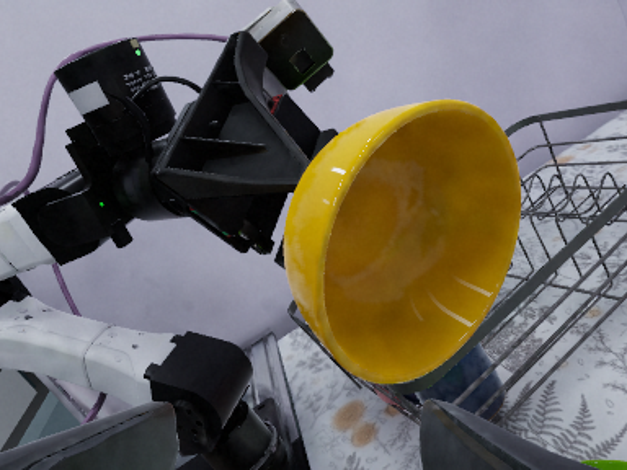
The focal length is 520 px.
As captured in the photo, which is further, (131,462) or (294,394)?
(294,394)

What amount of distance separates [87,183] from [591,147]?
70.0cm

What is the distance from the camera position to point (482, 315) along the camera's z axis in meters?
0.228

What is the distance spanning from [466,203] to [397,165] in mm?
37

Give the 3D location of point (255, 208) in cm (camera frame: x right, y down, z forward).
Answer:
(-3.5, -1.6, 31.8)

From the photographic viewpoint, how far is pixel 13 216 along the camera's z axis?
1.307 ft

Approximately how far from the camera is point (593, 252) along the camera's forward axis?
54.3 cm

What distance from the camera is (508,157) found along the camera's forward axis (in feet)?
0.688

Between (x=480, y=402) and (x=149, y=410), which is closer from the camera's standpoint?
(x=149, y=410)

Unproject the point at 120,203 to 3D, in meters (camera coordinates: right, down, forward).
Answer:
(-0.137, -0.023, 0.373)

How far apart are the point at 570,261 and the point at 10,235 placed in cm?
53.5

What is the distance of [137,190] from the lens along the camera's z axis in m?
0.351

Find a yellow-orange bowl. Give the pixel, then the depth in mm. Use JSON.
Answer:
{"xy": [405, 260], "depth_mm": 250}

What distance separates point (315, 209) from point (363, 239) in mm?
75

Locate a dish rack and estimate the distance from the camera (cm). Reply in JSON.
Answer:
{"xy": [489, 323], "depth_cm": 34.8}

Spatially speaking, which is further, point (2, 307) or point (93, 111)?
point (2, 307)

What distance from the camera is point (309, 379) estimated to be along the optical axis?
638 millimetres

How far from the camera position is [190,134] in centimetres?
26.4

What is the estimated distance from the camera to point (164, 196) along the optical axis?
336mm
